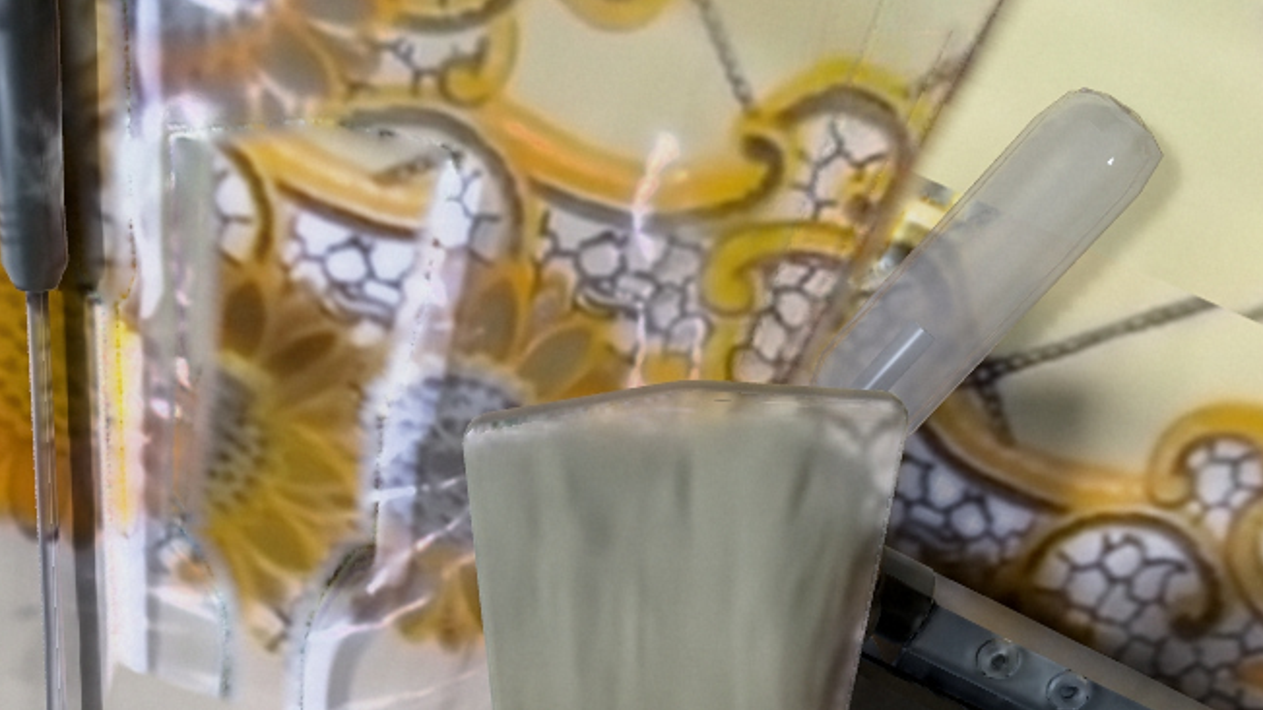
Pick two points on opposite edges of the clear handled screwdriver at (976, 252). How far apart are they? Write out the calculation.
True span ≈ 2.2 cm
Edges: (941, 219), (1033, 306)
Span in pixels = √((1033 − 941)² + (306 − 219)²) = 127 px
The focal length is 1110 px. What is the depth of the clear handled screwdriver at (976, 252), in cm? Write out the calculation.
Distance from the camera = focal length × true span / span in pixels = 1110 × 2.2 / 127 = 19.2 cm
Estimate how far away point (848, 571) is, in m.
0.13
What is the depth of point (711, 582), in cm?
13.4
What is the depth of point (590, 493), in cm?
13.2
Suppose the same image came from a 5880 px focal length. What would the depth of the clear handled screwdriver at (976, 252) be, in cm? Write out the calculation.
Distance from the camera = focal length × true span / span in pixels = 5880 × 2.2 / 127 = 101.9 cm
